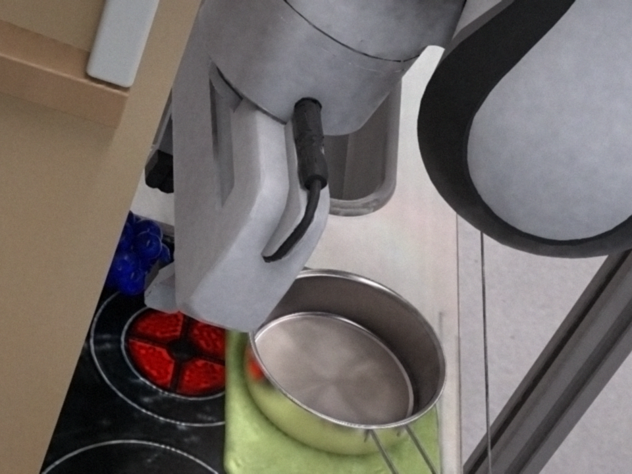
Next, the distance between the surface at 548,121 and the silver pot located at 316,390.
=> 10.4 inches.
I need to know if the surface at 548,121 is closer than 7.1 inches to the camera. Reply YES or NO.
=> NO.
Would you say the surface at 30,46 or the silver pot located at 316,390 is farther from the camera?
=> The silver pot located at 316,390.
